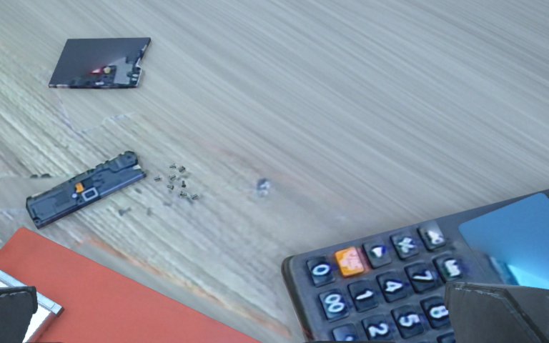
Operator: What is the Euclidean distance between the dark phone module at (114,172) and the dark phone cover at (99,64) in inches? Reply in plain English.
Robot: Taking depth into account, the dark phone module at (114,172) and the dark phone cover at (99,64) are 3.5 in apart.
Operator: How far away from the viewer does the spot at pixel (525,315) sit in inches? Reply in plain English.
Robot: Judging by eye, the spot at pixel (525,315) is 3.5 in from the camera.
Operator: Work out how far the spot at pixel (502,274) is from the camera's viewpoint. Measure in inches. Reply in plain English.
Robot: Looking through the camera, the spot at pixel (502,274) is about 11.8 in away.
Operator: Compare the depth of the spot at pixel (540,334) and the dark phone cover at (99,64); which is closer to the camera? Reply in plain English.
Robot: Looking at the spot at pixel (540,334) and the dark phone cover at (99,64), what sits nearer the lens is the spot at pixel (540,334).
